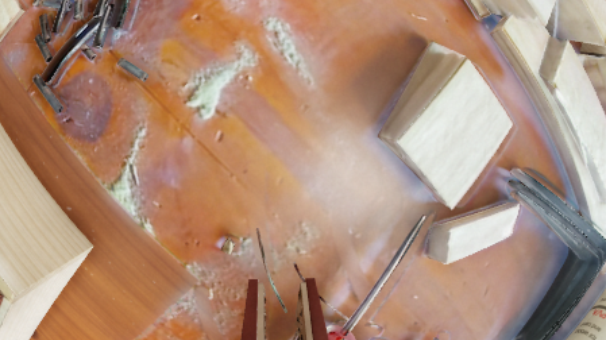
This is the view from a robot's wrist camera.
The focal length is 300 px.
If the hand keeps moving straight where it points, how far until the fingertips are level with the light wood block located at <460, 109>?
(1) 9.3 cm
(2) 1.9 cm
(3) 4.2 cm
3
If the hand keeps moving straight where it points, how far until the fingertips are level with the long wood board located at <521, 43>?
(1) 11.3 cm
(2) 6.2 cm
2
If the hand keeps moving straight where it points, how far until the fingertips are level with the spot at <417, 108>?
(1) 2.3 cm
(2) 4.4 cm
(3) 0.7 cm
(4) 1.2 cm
2
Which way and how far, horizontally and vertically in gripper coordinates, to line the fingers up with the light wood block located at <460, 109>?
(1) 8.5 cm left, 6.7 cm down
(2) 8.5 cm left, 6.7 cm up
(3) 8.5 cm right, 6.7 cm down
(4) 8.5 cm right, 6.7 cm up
4
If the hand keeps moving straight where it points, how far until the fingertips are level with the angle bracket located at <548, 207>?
2.0 cm
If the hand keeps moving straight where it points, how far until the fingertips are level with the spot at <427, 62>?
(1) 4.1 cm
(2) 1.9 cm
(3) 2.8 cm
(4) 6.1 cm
4
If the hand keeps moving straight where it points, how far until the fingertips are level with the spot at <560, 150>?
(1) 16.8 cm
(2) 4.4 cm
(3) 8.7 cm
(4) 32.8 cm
2
